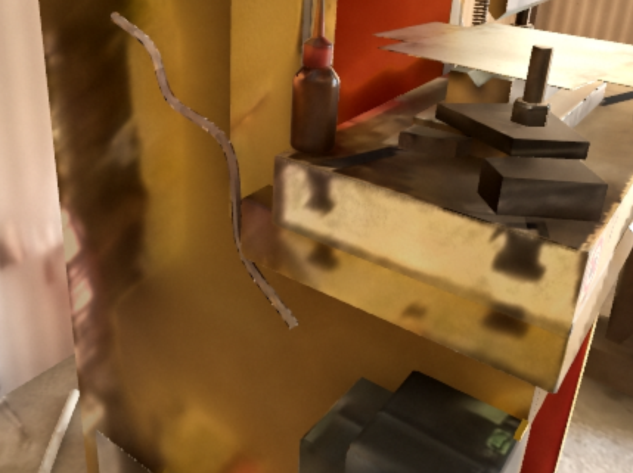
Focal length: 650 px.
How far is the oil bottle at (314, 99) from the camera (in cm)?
55.8
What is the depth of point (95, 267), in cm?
93.9
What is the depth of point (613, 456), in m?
1.38
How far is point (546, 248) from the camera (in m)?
0.43
